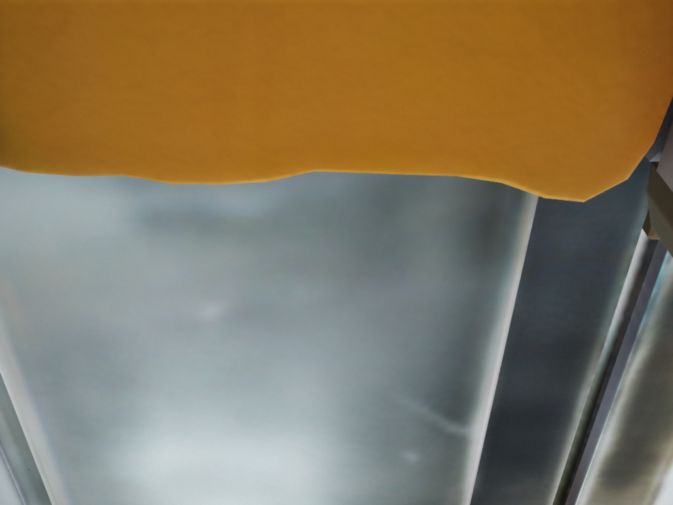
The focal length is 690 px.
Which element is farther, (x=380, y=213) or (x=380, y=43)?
(x=380, y=213)

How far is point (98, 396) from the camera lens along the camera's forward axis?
0.549 feet

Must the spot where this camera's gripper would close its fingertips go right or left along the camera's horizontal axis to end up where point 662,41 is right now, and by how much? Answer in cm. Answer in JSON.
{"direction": "right", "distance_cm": 3.3}

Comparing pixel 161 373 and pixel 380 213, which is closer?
pixel 380 213

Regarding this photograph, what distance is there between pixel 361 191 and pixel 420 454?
0.273ft

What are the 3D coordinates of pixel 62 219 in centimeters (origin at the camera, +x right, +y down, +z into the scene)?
(-5.4, -0.7, 13.7)

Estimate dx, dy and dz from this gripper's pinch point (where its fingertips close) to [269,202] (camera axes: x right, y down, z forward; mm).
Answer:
(-10, 7, 60)

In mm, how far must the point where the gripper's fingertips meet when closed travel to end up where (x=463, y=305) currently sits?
88

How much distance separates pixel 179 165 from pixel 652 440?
8.76 inches

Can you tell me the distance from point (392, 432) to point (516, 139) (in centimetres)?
12.3

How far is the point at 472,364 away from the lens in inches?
6.43

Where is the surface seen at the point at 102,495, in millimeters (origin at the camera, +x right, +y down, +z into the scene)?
(-65, 67, 191)

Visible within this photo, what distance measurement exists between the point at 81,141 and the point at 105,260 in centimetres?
7.9

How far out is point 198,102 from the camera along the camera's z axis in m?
0.066

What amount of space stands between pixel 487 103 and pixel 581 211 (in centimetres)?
12.6

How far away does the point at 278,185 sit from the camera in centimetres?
13.3

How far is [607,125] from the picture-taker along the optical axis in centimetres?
6.8

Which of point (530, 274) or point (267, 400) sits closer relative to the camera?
point (267, 400)

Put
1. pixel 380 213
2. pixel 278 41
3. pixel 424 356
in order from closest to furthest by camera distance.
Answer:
pixel 278 41 < pixel 380 213 < pixel 424 356

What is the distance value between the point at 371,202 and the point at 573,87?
7.2cm

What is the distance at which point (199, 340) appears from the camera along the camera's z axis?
15.7cm

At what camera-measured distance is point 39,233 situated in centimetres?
13.9

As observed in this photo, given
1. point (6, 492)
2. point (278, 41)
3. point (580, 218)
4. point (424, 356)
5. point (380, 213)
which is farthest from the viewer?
point (6, 492)

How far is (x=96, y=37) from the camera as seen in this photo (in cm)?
6.2

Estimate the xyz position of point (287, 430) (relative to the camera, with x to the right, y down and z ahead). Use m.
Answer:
(-0.012, 0.045, 0.176)

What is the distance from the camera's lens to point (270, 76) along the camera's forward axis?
0.064m
